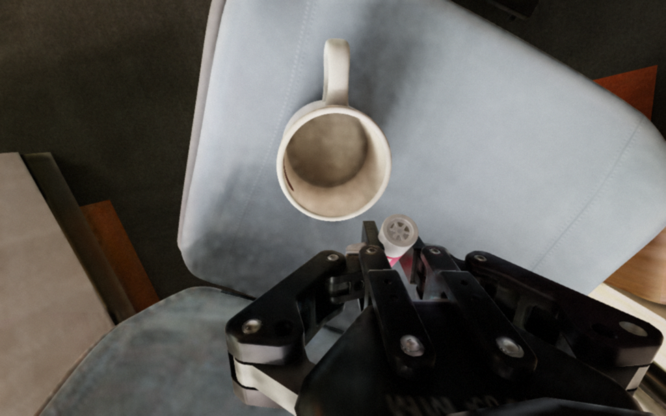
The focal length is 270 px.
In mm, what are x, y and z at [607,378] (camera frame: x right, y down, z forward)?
(70, 44, 68)

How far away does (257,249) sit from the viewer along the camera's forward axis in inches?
13.07

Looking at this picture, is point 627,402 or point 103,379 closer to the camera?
point 627,402

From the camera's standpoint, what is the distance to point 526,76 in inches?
10.90

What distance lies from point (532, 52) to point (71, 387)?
1.677ft

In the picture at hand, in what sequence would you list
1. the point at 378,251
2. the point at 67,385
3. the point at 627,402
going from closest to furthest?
the point at 627,402 < the point at 378,251 < the point at 67,385

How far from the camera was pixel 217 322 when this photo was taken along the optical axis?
12.52 inches

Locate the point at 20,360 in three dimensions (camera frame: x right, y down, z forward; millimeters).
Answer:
(-844, 412, 718)

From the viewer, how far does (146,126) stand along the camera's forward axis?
2.898ft

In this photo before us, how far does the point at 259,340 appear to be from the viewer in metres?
0.075

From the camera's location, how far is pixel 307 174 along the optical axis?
0.302 m

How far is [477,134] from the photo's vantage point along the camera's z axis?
292 millimetres

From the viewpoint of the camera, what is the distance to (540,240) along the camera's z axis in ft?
1.026

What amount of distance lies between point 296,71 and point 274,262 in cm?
22.2

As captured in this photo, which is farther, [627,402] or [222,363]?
[222,363]

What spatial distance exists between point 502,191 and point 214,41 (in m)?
0.334

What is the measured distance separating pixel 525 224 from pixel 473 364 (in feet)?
1.010
